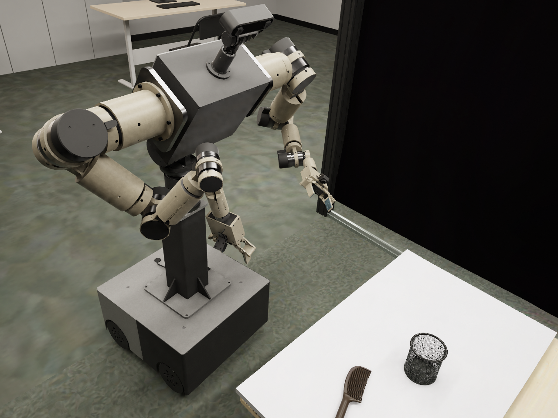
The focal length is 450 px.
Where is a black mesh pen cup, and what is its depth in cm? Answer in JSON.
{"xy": [426, 376], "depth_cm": 115.3}
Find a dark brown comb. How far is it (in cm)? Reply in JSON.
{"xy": [359, 382], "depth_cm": 112.2}
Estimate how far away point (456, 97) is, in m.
2.044
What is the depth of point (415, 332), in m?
1.276
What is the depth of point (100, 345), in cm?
193.8
